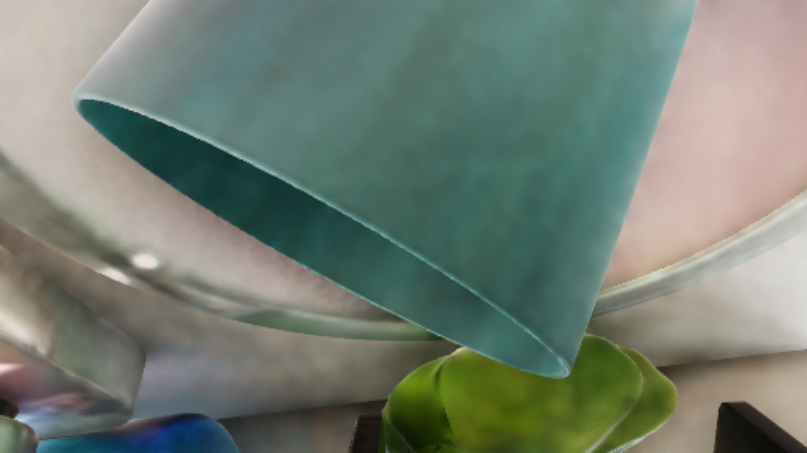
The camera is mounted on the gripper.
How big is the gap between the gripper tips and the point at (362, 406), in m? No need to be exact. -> around 0.06 meters
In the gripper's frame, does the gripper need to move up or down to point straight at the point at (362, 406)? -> down
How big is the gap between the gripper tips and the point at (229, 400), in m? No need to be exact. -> around 0.10 meters
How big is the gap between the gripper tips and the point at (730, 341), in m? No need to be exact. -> around 0.06 meters
